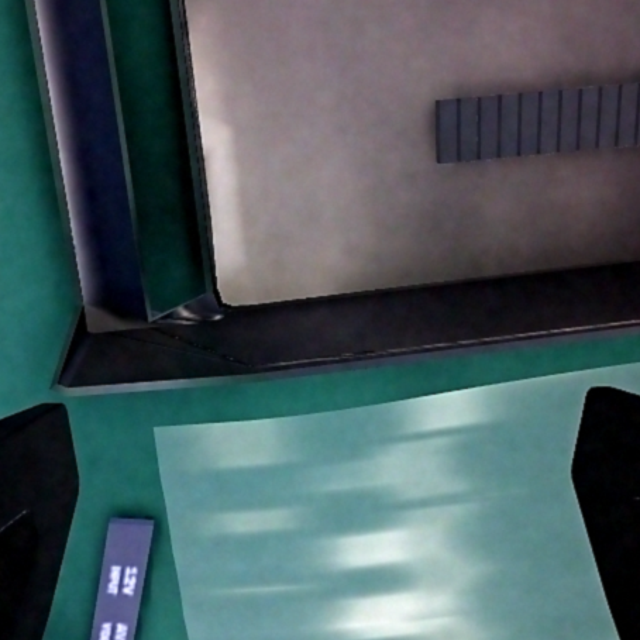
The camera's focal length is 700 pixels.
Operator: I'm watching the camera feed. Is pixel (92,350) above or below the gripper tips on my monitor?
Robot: above
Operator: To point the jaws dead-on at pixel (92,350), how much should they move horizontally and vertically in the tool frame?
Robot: left: 4.9 cm, then down: 1.8 cm
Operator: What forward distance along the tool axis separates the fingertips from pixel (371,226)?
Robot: ~9.2 cm
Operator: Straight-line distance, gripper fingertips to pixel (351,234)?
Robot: ~9.2 cm
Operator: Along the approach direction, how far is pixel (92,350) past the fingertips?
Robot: ~5.8 cm
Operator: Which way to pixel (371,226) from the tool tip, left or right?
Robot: right
